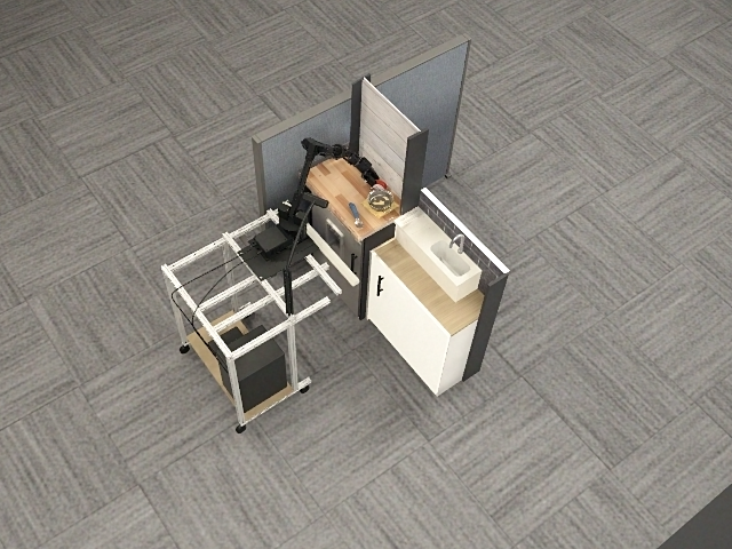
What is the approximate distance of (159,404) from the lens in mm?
3394

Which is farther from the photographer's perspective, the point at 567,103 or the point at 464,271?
the point at 567,103

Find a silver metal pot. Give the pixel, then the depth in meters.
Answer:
(379, 192), 3.257 meters

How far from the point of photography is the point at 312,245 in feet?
10.254

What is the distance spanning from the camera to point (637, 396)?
3.492 metres

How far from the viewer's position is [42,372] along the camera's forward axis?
3458 millimetres

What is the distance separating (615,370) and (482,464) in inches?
28.99

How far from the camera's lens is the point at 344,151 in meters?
3.190

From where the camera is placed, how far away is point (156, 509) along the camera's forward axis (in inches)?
123.95

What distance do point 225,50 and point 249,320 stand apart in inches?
68.66

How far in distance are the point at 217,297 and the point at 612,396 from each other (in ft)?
5.461

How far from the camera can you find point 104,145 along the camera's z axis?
13.731 feet

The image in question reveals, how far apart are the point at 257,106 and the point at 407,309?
1676 millimetres

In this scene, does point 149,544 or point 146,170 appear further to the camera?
point 146,170

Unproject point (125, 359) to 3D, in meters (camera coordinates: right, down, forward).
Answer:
(-0.995, 0.352, 3.504)

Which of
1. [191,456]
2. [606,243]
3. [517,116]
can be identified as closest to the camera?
[191,456]

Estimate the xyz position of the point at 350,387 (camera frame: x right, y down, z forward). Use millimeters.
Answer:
(-63, 461, 3469)

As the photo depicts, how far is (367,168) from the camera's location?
3245 millimetres
